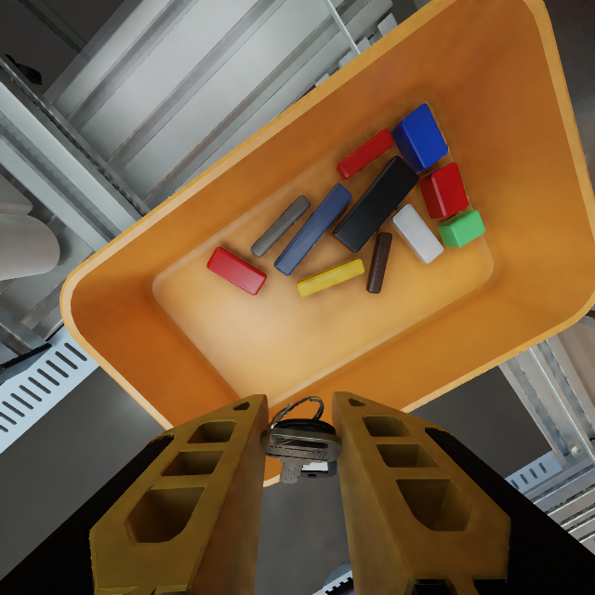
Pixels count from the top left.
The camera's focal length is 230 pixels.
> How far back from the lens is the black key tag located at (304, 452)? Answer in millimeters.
76
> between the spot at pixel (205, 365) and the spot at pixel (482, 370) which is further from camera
spot at pixel (205, 365)
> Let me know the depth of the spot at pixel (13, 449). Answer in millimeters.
201
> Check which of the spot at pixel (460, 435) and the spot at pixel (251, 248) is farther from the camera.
spot at pixel (460, 435)
